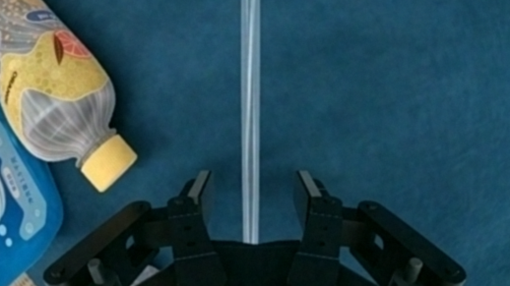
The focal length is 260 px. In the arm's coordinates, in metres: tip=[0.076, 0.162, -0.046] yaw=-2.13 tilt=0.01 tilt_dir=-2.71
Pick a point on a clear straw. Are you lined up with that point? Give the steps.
Clear straw: at (252, 80)
Where the gripper would land: (253, 178)
Offset right in the image ≈ -0.001 m
Offset up in the image ≈ 0.062 m
Image right, in the arm's axes = (cos(yaw), sin(yaw)) = (cos(-2.13), sin(-2.13)) = (-0.531, -0.848)
Image up, in the arm's axes = (-sin(yaw), cos(yaw)) = (0.848, -0.531)
Move = offset right · image right + offset up · image up = -0.001 · (-0.531, -0.848) + 0.062 · (0.848, -0.531) = (0.053, -0.032) m
New position = tip + move = (0.076, 0.162) + (0.053, -0.032) = (0.129, 0.130) m
Distance to move = √(0.053² + (-0.032)²) = 0.062 m
Lined up (within 0.02 m)? 0.062 ≥ 0.02, so no
